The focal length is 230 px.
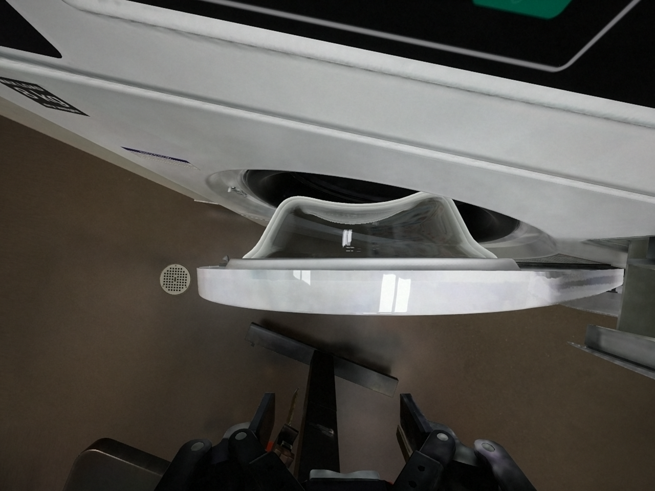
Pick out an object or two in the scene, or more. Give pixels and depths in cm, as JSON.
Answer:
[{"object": "washer door", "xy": [415, 230], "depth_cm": 26.2}]

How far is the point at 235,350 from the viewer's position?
982 millimetres

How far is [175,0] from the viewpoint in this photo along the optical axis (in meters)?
0.080

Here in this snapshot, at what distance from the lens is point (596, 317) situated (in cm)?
99.1

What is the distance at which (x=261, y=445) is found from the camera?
11.0 cm

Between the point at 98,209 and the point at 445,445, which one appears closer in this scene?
the point at 445,445

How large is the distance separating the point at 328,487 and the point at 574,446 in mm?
1528

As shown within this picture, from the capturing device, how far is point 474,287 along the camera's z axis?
20.3 centimetres

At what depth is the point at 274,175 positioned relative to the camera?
44.1 centimetres

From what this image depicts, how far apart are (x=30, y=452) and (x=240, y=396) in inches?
34.91

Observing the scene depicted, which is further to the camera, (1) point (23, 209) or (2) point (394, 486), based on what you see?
(1) point (23, 209)

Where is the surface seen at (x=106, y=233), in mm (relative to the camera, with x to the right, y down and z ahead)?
(-948, -52, 1005)

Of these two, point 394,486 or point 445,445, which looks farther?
point 445,445

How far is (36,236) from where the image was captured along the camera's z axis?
3.293ft

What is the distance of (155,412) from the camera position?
969mm

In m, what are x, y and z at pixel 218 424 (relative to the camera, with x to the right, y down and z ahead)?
(-0.451, 0.741, 0.967)

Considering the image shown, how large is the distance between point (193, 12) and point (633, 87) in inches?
5.92

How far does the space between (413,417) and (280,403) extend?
1.035m
